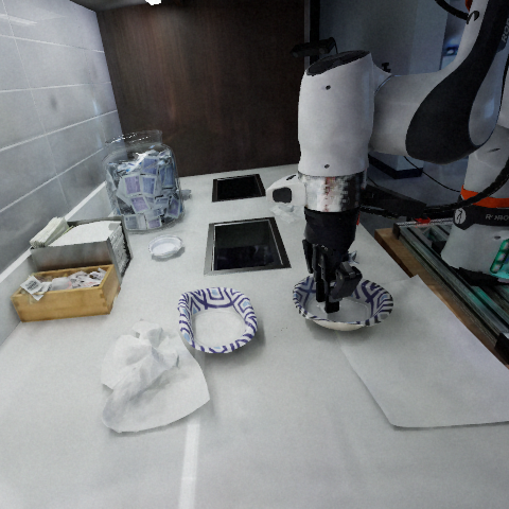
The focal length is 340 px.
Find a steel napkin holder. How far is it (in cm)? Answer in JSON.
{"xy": [55, 259], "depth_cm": 71.0}
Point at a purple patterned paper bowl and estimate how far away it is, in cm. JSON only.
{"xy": [221, 322], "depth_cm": 58.7}
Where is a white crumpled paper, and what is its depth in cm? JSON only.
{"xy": [142, 398], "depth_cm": 46.2}
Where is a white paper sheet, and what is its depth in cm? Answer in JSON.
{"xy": [428, 378], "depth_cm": 43.6}
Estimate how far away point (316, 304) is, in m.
0.594
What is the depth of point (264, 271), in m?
0.716
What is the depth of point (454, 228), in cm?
72.9
